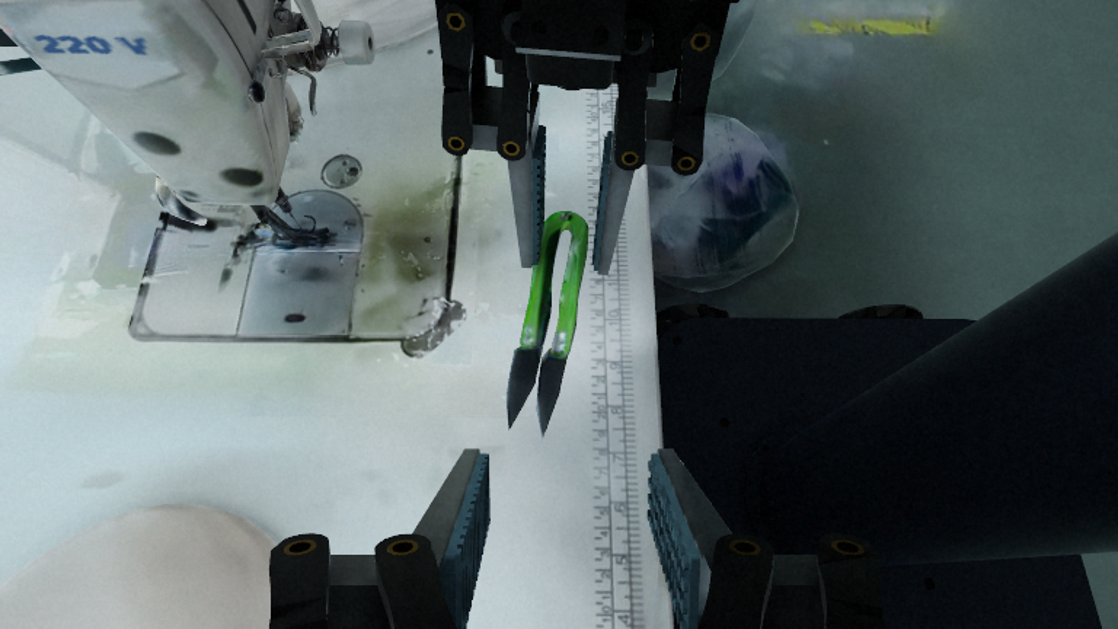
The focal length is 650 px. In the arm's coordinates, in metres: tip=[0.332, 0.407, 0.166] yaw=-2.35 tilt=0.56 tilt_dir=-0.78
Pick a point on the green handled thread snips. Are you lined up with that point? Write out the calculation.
Green handled thread snips: pixel (523, 363)
Spot straight below the gripper: (564, 526)
Error right in the image ≈ -0.018 m
Error up in the image ≈ 0.060 m
Image right, in the arm's axes = (cos(yaw), sin(yaw)) = (cos(-2.35), sin(-2.35)) = (-0.703, -0.711)
Image up, in the arm's axes = (-sin(yaw), cos(yaw)) = (0.711, -0.703)
Move = error right × image right + error up × image up = -0.018 × (-0.703, -0.711) + 0.060 × (0.711, -0.703) = (0.055, -0.029) m
New position = tip + move = (0.332, 0.407) + (0.055, -0.029) = (0.387, 0.378) m
Length of the move = √(0.055² + (-0.029)²) = 0.062 m
Lined up (within 0.02 m)? 0.062 ≥ 0.02, so no
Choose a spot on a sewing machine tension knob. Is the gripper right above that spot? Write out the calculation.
Sewing machine tension knob: pixel (364, 51)
Spot straight below the gripper: (564, 526)
Error right in the image ≈ -0.090 m
Error up in the image ≈ 0.194 m
Image right, in the arm's axes = (cos(yaw), sin(yaw)) = (cos(-2.35), sin(-2.35)) = (-0.703, -0.711)
Image up, in the arm's axes = (-sin(yaw), cos(yaw)) = (0.711, -0.703)
Move = error right × image right + error up × image up = -0.090 × (-0.703, -0.711) + 0.194 × (0.711, -0.703) = (0.201, -0.072) m
New position = tip + move = (0.332, 0.407) + (0.201, -0.072) = (0.533, 0.335) m
Length of the move = √(0.201² + (-0.072)²) = 0.214 m
Lined up (within 0.02 m)? 0.214 ≥ 0.02, so no
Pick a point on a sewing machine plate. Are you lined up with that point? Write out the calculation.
Sewing machine plate: pixel (297, 284)
Spot straight below the gripper: (564, 526)
Error right in the image ≈ -0.158 m
Error up in the image ≈ 0.137 m
Image right, in the arm's axes = (cos(yaw), sin(yaw)) = (cos(-2.35), sin(-2.35)) = (-0.703, -0.711)
Image up, in the arm's axes = (-sin(yaw), cos(yaw)) = (0.711, -0.703)
Move = error right × image right + error up × image up = -0.158 × (-0.703, -0.711) + 0.137 × (0.711, -0.703) = (0.208, 0.016) m
New position = tip + move = (0.332, 0.407) + (0.208, 0.016) = (0.540, 0.423) m
Length of the move = √(0.208² + 0.016²) = 0.209 m
Lined up (within 0.02 m)? 0.209 ≥ 0.02, so no
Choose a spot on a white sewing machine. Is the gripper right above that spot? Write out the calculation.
White sewing machine: pixel (220, 104)
Spot straight below the gripper: (564, 526)
Error right in the image ≈ -0.134 m
Error up in the image ≈ 0.144 m
Image right, in the arm's axes = (cos(yaw), sin(yaw)) = (cos(-2.35), sin(-2.35)) = (-0.703, -0.711)
Image up, in the arm's axes = (-sin(yaw), cos(yaw)) = (0.711, -0.703)
Move = error right × image right + error up × image up = -0.134 × (-0.703, -0.711) + 0.144 × (0.711, -0.703) = (0.197, -0.006) m
New position = tip + move = (0.332, 0.407) + (0.197, -0.006) = (0.529, 0.401) m
Length of the move = √(0.197² + (-0.006)²) = 0.197 m
Lined up (within 0.02 m)? 0.197 ≥ 0.02, so no
